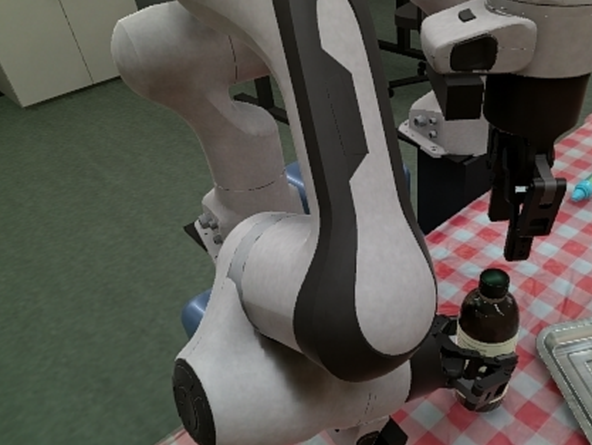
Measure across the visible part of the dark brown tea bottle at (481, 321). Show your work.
Real size ≈ 6.1 cm
Edge pixels: (458, 318), (519, 327)
Size in pixels = √((519 - 458)² + (327 - 318)²) = 62 px
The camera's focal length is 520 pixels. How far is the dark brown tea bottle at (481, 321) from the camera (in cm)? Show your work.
Distance = focal length × real size / size in pixels = 520 × 6.1 / 62 = 51.2 cm
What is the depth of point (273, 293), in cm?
32.6
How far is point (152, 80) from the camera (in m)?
0.617
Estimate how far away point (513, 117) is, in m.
0.387
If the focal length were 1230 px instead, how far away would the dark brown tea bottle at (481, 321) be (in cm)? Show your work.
Distance = focal length × real size / size in pixels = 1230 × 6.1 / 62 = 121.0 cm
